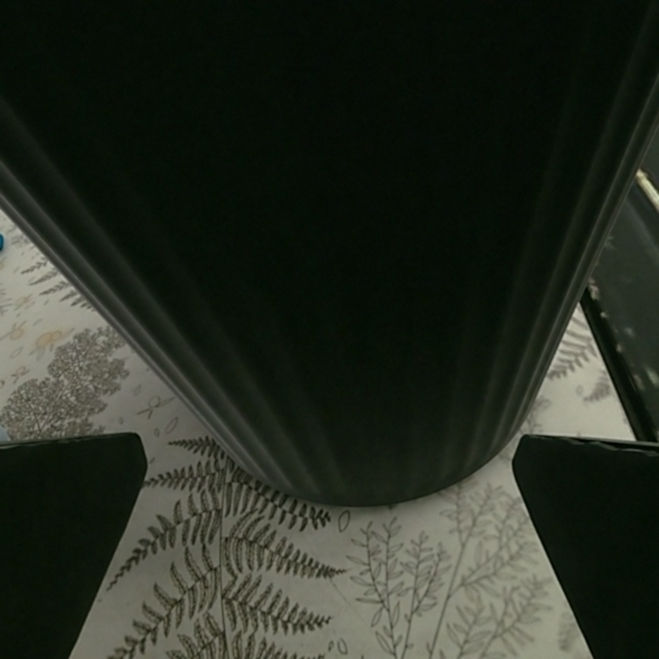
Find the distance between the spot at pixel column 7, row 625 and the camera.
Approx. 2.7 inches.
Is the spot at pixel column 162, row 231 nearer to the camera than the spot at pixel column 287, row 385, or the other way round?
The spot at pixel column 162, row 231.
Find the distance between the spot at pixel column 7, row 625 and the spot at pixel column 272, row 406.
Approx. 3.2 inches.
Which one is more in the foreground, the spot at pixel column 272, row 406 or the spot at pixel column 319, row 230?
The spot at pixel column 319, row 230.
